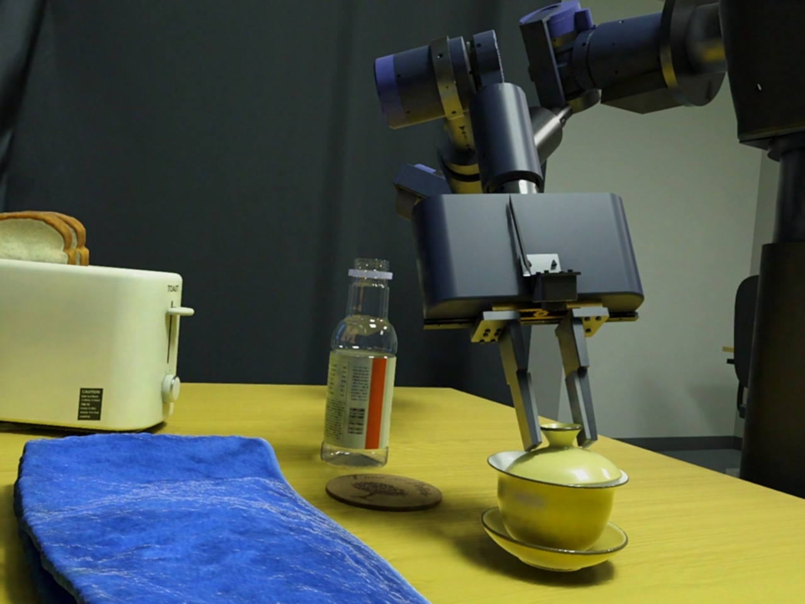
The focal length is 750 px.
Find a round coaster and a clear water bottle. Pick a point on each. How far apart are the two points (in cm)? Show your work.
Round coaster: pixel (395, 489), depth ≈ 61.0 cm
Clear water bottle: pixel (345, 447), depth ≈ 67.7 cm
Offset in the image plane ≈ 5.0 cm
Depth offset = 67.7 - 61.0 = 6.7 cm
Distance = sqrt(offset in the image plane^2 + depth offset^2) = sqrt(5.0^2 + 6.7^2) = 8.4 cm
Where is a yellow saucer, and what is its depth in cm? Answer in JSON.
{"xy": [566, 563], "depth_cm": 45.1}
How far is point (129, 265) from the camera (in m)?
1.323
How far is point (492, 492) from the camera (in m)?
0.646
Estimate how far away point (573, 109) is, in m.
1.186
